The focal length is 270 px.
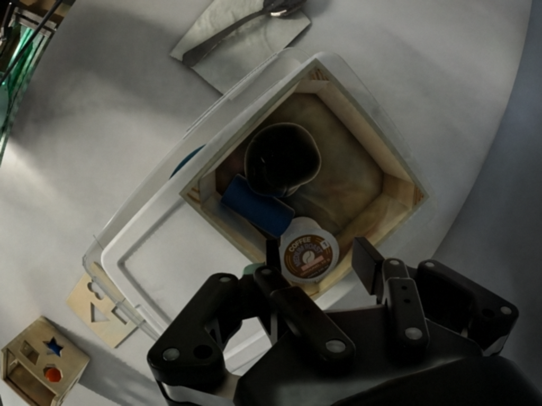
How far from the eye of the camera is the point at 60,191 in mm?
351

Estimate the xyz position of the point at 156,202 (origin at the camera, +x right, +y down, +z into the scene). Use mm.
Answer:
(-110, 0, 244)

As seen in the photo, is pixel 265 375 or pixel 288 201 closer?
pixel 265 375

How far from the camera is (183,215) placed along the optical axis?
0.250 metres

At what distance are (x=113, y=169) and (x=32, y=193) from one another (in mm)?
196

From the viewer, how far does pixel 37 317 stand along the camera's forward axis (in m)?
0.393

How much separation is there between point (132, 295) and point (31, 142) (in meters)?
0.348

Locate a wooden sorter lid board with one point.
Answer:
[79, 305]

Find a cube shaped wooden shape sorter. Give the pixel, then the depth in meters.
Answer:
(19, 375), 0.312 meters

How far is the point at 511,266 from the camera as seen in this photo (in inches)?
9.15

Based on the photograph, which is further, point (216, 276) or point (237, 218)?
point (237, 218)

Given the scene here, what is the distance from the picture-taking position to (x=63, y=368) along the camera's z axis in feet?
1.111

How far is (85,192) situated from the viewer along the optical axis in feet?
1.159

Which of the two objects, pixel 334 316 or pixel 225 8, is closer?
pixel 334 316

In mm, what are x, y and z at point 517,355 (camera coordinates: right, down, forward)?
(255, 158, 162)

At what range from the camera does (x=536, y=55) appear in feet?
0.920

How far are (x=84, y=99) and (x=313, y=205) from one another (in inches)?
14.82

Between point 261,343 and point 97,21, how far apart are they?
0.523 meters

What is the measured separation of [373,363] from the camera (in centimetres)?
6.6
